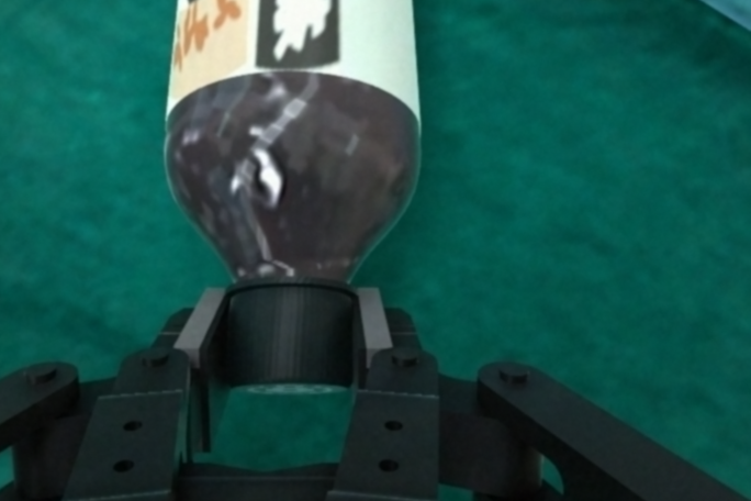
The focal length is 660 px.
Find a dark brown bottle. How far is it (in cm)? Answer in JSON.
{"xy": [338, 113], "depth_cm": 14.2}
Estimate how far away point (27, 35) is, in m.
0.247
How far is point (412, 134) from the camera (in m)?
0.157
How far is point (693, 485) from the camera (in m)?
0.085
